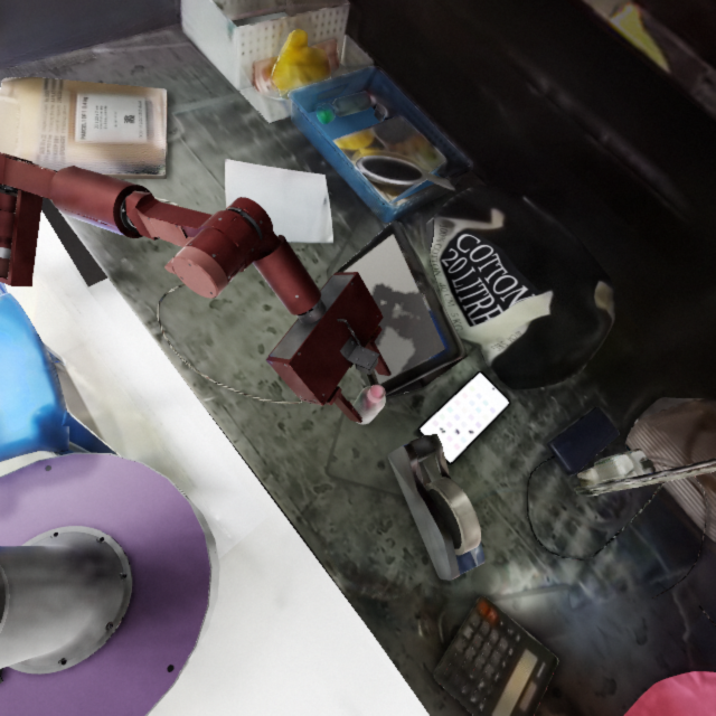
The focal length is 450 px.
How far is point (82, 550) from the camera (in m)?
0.861
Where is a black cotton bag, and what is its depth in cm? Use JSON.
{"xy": [524, 323], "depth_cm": 75.3}
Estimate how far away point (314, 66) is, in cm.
95.2
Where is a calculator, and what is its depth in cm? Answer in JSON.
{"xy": [484, 650], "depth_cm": 61.9}
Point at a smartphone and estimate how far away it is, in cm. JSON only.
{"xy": [459, 435], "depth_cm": 74.3}
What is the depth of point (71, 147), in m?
0.813
